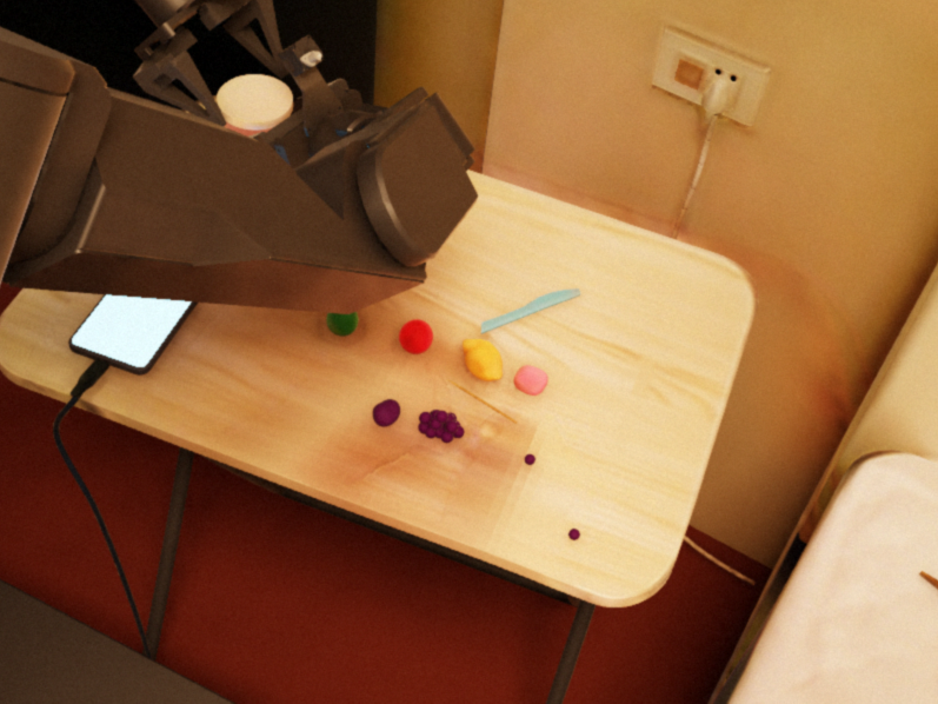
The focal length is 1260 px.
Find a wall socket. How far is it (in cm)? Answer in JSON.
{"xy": [680, 58], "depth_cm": 129.3}
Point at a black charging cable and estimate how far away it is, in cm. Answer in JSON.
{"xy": [93, 370], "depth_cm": 103.9}
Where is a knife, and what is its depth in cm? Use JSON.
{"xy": [569, 293], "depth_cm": 115.7}
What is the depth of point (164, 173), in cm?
59.7
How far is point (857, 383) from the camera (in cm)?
146.9
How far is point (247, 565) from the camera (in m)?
1.698
